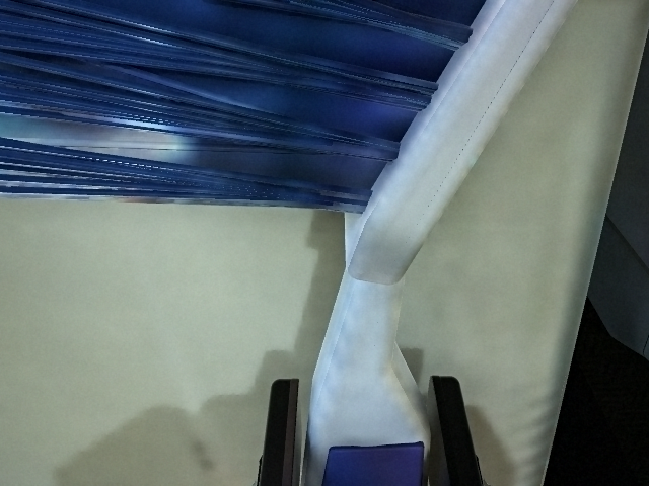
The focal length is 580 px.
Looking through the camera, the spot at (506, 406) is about 6.6 inches away.
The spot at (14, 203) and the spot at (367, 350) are 3.6 inches apart.
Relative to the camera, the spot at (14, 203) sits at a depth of 5.3 inches.
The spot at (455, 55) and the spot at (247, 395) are 4.9 inches apart.
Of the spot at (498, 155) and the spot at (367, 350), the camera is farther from the spot at (498, 155).
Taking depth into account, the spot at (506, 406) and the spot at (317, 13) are 5.4 inches apart.
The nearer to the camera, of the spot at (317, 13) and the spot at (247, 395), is the spot at (317, 13).
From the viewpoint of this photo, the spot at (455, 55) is 2.9 inches away.
